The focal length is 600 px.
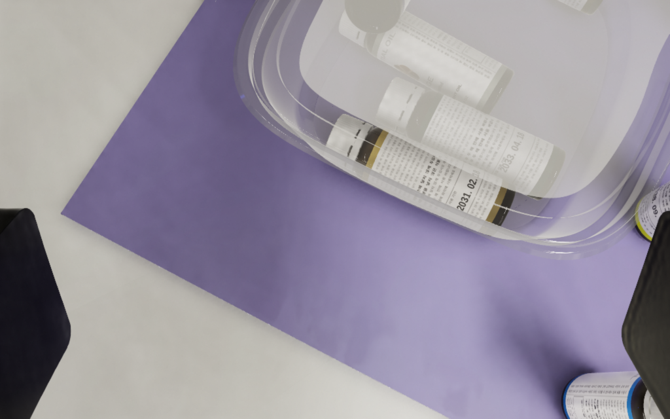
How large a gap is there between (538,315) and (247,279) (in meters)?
0.123

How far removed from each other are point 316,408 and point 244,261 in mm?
67

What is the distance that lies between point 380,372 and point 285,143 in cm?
10.8

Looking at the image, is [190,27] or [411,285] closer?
[411,285]

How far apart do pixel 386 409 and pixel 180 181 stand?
13.1 cm

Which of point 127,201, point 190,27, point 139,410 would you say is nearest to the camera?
point 139,410

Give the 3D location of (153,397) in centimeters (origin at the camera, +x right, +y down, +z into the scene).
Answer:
(-7.3, 7.6, 24.0)

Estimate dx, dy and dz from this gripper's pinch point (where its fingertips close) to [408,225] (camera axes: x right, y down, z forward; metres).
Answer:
(0.031, 0.004, 0.175)

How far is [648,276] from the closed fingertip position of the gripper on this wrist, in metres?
0.039

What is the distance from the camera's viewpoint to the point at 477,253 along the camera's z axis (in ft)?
0.838

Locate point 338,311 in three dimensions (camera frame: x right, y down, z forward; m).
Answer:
(0.002, 0.042, 0.248)

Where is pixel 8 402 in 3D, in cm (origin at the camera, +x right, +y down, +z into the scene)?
(-3.6, 2.1, 6.5)

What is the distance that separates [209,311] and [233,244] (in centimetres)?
3.0

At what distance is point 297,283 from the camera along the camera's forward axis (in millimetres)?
251

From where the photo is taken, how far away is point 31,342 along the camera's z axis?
0.232ft

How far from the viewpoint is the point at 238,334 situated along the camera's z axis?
0.248 metres

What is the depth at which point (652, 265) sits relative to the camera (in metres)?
0.073

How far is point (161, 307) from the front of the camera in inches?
9.86

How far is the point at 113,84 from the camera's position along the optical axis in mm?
280

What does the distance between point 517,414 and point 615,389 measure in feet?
0.168

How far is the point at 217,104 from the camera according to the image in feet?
0.900

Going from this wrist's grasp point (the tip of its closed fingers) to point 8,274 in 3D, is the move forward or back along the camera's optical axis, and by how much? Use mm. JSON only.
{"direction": "back", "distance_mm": 18}

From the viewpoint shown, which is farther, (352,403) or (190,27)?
(190,27)

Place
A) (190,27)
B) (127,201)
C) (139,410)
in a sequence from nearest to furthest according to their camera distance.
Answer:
1. (139,410)
2. (127,201)
3. (190,27)

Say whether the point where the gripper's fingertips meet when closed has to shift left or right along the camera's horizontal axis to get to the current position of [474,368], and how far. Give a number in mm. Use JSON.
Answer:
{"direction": "right", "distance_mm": 55}

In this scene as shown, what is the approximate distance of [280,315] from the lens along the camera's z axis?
0.247 metres

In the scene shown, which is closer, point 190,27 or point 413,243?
point 413,243
